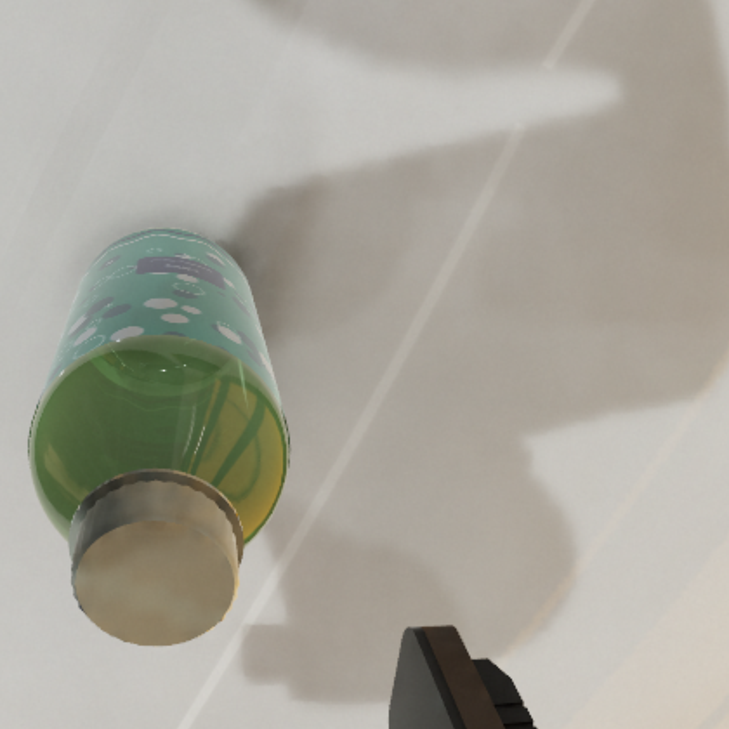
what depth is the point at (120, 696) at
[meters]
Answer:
0.341 m.
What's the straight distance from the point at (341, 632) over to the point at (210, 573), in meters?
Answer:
0.226 m.
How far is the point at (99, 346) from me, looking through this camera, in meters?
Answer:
0.166 m.
